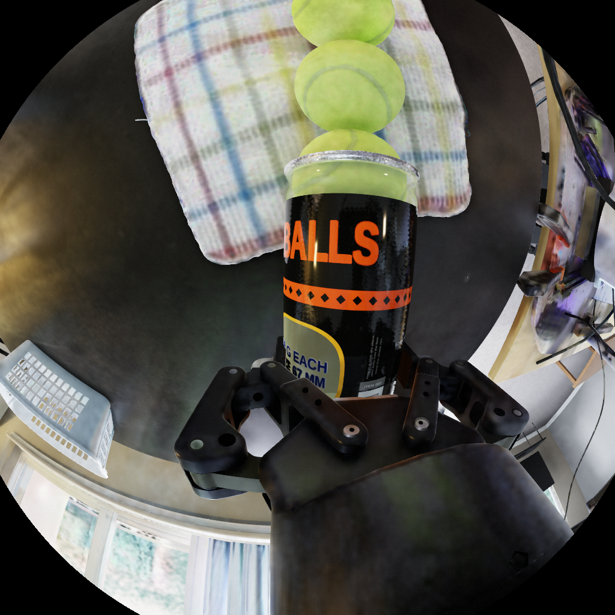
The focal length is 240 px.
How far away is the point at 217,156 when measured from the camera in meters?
0.148

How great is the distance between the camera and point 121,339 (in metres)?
0.235

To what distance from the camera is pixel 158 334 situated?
0.232 metres

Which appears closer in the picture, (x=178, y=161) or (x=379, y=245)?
(x=379, y=245)

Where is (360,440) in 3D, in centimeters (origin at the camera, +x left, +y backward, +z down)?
(-1.6, -6.5, 4.1)

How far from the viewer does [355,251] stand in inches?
3.86

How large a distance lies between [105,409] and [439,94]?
594mm

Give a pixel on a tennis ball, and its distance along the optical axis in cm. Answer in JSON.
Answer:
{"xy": [369, 103], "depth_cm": 8.8}

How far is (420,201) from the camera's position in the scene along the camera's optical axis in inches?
6.67

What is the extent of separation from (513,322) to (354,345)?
0.384 meters

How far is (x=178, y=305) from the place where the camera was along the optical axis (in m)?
0.215

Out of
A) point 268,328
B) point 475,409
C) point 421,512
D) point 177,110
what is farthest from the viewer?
point 268,328

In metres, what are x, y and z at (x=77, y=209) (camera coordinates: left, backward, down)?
(0.235, -0.152, -0.100)

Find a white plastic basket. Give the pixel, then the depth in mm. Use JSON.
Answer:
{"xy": [95, 407], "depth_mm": 267}

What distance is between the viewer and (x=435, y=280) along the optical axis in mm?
213

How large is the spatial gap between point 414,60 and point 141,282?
0.318 metres

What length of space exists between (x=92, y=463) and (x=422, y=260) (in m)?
0.666

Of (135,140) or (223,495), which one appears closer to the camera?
(223,495)

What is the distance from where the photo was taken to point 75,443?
194 millimetres
